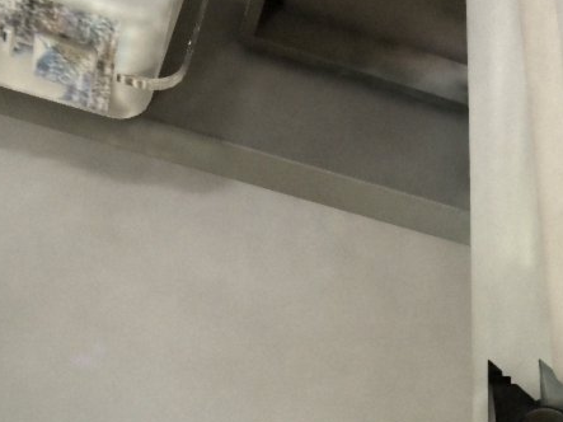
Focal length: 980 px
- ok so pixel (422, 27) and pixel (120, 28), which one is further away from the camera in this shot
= pixel (422, 27)
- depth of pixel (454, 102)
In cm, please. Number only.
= 44.4
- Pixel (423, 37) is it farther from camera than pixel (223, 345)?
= yes
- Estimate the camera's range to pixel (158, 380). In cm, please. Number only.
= 33.0
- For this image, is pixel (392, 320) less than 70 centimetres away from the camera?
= yes
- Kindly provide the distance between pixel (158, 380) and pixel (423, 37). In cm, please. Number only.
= 21.7
